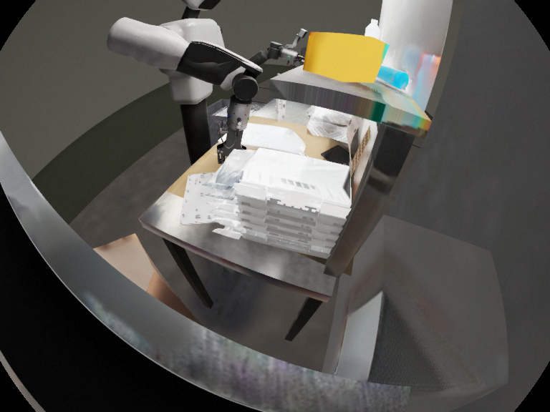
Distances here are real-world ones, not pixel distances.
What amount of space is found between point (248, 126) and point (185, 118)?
308 millimetres

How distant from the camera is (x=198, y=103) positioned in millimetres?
866

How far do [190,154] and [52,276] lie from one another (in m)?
0.97

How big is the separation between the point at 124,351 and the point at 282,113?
1.07m

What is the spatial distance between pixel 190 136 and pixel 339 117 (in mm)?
709

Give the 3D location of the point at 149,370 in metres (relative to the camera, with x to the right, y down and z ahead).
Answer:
(-0.135, 0.176, 0.158)

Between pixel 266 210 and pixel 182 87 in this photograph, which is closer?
pixel 266 210

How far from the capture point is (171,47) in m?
0.33

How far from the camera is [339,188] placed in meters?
0.42

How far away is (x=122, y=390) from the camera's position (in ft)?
0.43

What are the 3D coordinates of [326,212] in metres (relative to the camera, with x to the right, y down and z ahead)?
(0.094, 0.013, 0.393)

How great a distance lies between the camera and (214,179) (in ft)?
1.48

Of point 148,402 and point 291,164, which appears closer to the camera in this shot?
point 148,402

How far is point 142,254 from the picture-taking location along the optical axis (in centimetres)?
69.2

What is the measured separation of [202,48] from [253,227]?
417 mm

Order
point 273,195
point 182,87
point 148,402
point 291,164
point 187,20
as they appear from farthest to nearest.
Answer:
point 182,87, point 187,20, point 291,164, point 273,195, point 148,402

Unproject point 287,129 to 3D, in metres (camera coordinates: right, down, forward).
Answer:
(0.057, -0.349, 0.943)

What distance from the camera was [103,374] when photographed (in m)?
0.13

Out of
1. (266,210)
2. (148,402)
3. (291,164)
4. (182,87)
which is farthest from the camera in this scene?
(182,87)

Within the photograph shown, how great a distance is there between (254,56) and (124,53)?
75.4 cm

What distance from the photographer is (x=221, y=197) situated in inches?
16.06

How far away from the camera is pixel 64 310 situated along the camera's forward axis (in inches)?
6.04

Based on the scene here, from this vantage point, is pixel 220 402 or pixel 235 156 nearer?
pixel 220 402
